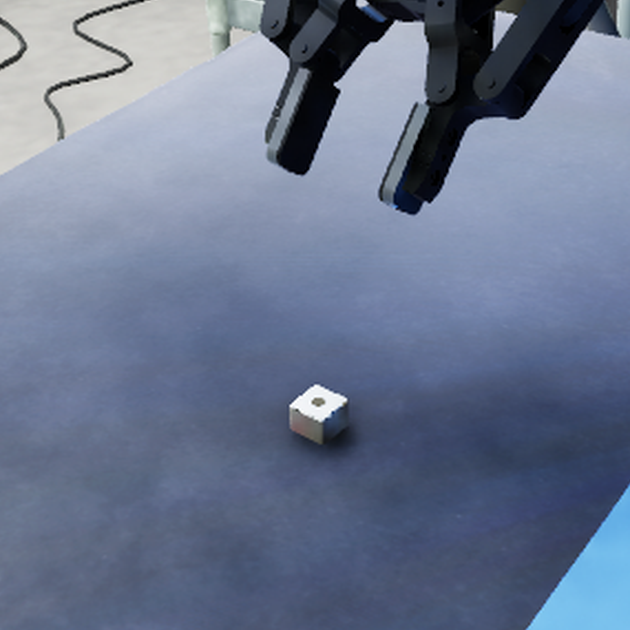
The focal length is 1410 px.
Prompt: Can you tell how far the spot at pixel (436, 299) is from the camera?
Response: 61.4 cm.

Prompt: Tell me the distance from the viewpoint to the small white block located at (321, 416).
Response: 53.0 cm.

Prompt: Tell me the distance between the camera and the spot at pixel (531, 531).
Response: 49.3 cm.

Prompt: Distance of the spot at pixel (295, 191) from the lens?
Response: 70.1 cm.

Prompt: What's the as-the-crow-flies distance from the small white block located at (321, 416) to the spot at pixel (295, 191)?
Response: 19.8 cm.

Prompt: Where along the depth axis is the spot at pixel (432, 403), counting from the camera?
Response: 55.4 cm.

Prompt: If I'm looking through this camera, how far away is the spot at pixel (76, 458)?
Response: 53.5 cm.

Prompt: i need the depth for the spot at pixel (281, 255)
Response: 65.0 cm.

